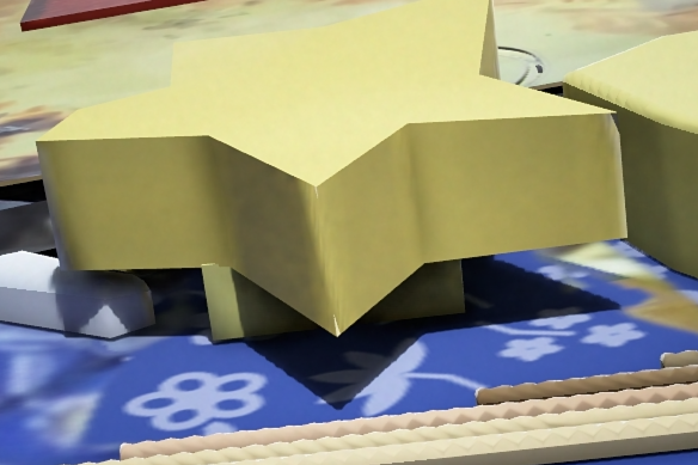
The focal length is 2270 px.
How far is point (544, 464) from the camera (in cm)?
27.1
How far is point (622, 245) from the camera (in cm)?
33.8
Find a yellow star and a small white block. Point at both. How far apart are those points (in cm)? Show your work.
Yellow star: pixel (332, 166), depth ≈ 28.6 cm
Small white block: pixel (38, 286), depth ≈ 33.3 cm
Offset in the image plane ≈ 4.6 cm
Depth offset = 33.3 − 28.6 = 4.7 cm
Total distance = √(offset in the image plane² + depth offset²) = √(4.6² + 4.7²) = 6.6 cm
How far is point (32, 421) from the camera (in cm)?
30.4
